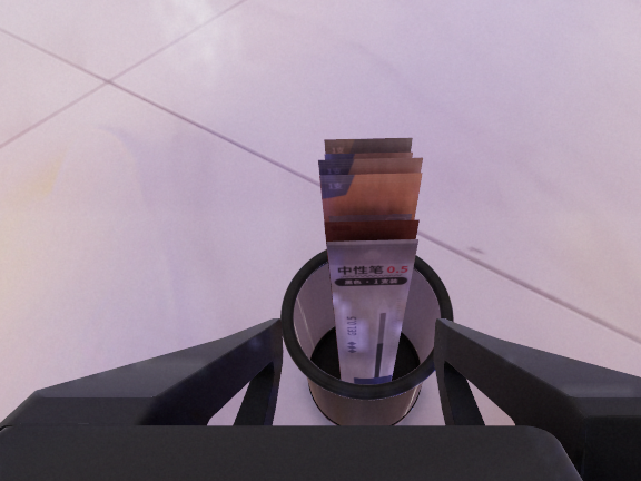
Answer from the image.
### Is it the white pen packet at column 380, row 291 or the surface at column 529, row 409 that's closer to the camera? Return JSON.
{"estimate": "surface at column 529, row 409"}

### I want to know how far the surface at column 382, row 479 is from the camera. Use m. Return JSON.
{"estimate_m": 0.045}

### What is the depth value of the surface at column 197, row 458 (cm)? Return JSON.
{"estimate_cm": 4.8}

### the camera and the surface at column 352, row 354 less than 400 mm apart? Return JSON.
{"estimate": true}

